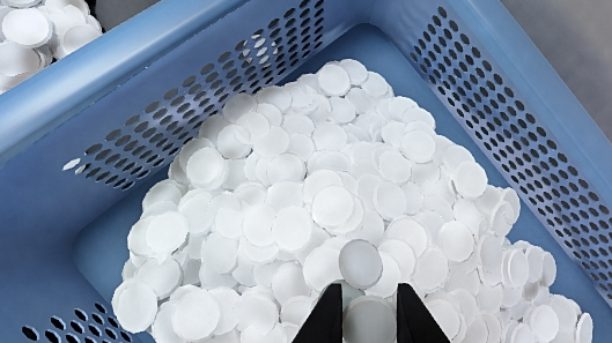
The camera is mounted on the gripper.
Q1. If the end effector wanted to touch the blue mesh basket near column 12, row 209, how should it shift along each of its own axes? In m, please. Format: JSON Count right and down and forward as positive.
A1. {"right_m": -0.106, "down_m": -0.014, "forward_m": 0.022}

